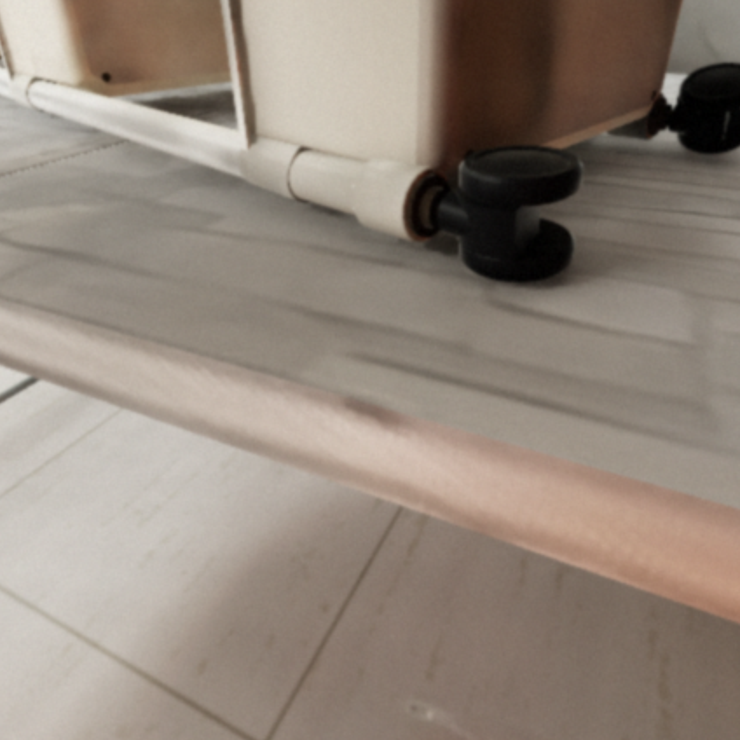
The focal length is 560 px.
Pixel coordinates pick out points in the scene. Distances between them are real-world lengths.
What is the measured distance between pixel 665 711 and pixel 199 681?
0.41m

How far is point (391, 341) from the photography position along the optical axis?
0.12 metres

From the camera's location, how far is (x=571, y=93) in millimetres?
166

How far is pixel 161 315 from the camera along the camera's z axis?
0.13 m

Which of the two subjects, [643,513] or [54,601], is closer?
[643,513]

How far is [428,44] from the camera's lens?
0.397 feet

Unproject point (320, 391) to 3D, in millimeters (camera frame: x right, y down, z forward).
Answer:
(-9, 4, 104)

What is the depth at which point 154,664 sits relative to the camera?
1.811ft

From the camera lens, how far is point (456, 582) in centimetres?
60.8

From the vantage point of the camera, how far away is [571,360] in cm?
10.7

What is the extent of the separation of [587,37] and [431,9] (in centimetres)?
7.2

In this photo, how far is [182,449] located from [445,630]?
411 mm

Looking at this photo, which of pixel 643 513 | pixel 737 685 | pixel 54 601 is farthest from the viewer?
pixel 54 601

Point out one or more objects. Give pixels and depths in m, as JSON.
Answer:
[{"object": "caster", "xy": [700, 121], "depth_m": 0.211}]

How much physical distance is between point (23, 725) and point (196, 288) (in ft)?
1.79

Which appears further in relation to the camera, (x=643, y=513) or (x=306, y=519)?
(x=306, y=519)

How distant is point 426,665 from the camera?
542mm

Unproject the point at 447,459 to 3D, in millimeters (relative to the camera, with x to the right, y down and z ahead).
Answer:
(14, 15, 98)
